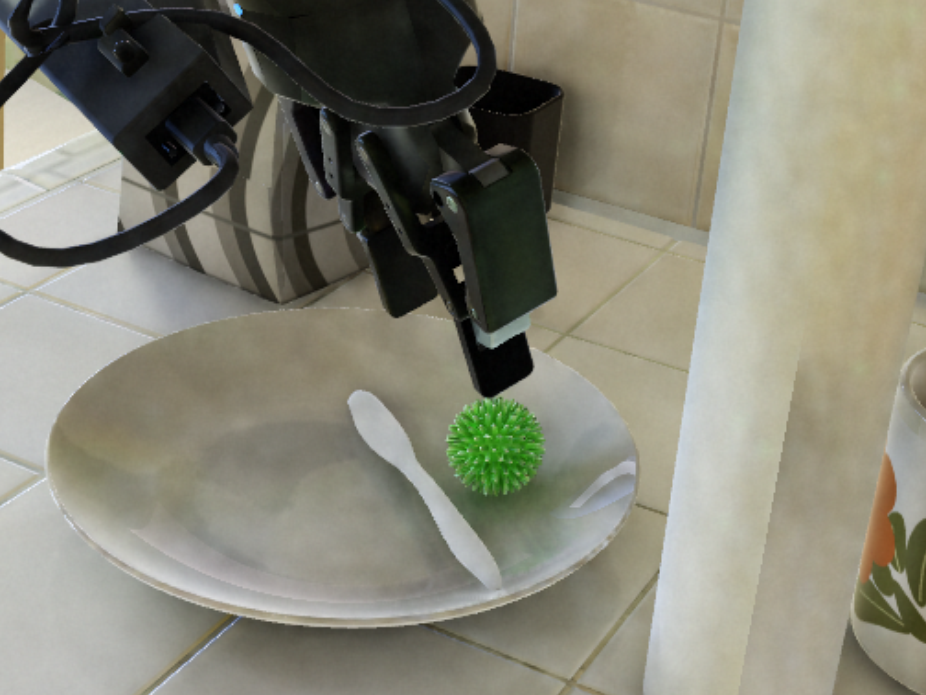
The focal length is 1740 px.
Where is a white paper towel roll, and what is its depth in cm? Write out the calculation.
Position in the image: (827, 324)
Opposite edges: (705, 263), (914, 307)
Span in the image = √((914 − 705)² + (307 − 263)²) = 214 px
True span ≈ 5.9 cm
Distance = focal length × true span / span in the image = 1740 × 5.9 / 214 = 48.0 cm
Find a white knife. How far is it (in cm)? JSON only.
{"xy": [474, 550], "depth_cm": 59.9}
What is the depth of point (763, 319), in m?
0.479
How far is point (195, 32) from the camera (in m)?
0.463
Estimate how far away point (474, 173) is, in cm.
51.9
